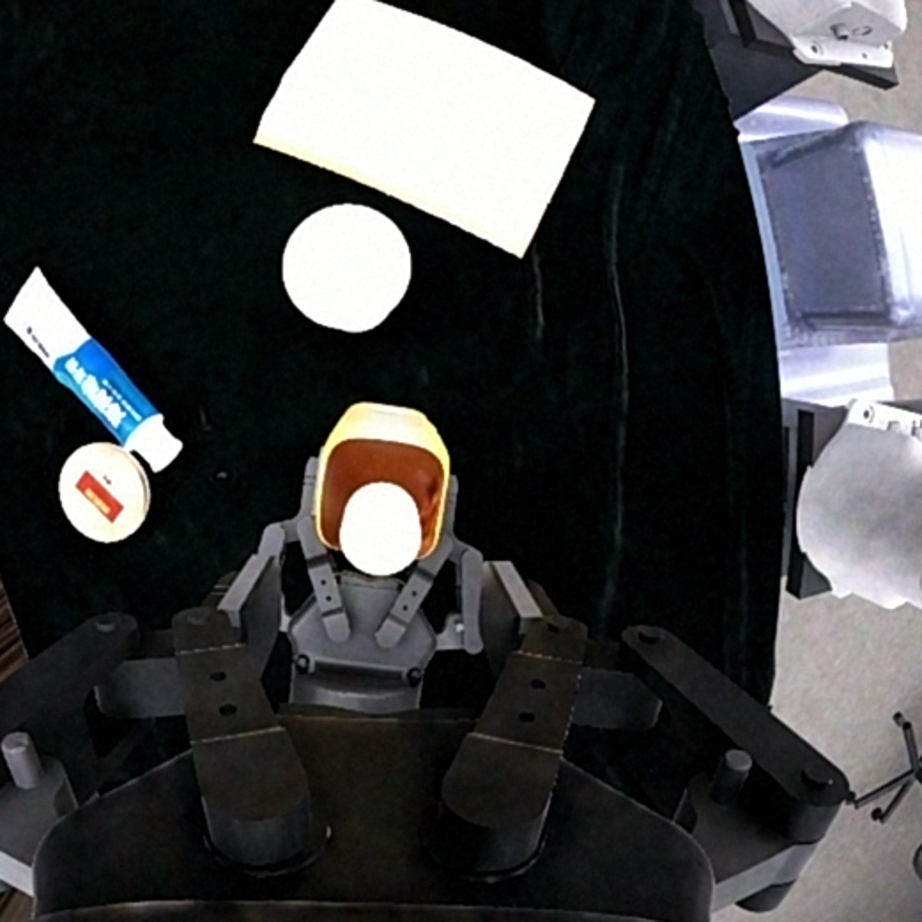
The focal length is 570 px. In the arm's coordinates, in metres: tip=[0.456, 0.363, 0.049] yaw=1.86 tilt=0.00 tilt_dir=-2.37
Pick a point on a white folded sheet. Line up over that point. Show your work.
White folded sheet: at (358, 75)
Going straight down, the gripper lands at: (382, 537)
Error right in the image ≈ -0.026 m
Error up in the image ≈ 0.275 m
Image right, in the arm's axes = (cos(yaw), sin(yaw)) = (cos(1.86), sin(1.86)) = (-0.285, 0.958)
Image up, in the arm's axes = (-sin(yaw), cos(yaw)) = (-0.958, -0.285)
Move = error right × image right + error up × image up = -0.026 × (-0.285, 0.958) + 0.275 × (-0.958, -0.285) = (-0.256, -0.103) m
New position = tip + move = (0.456, 0.363) + (-0.256, -0.103) = (0.200, 0.260) m
Distance to move = √((-0.256)² + (-0.103)²) = 0.276 m
Already lined up (within 0.02 m)? 0.276 ≥ 0.02, so no
